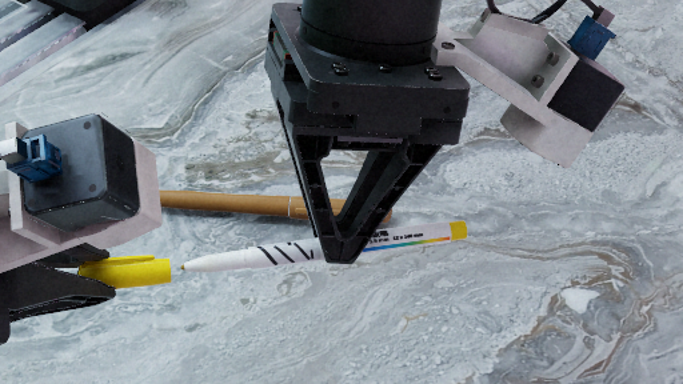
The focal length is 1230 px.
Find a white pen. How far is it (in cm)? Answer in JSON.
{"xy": [278, 256], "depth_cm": 54.3}
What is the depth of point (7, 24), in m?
0.866
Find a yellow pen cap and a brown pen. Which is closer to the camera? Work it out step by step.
Yellow pen cap: at (142, 275), depth ~ 53.2 cm
Brown pen: at (170, 199), depth ~ 71.3 cm
Compare the depths: 53.2 < 71.3
Closer to the camera: yellow pen cap
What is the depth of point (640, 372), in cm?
64.0
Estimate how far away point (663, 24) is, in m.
0.902
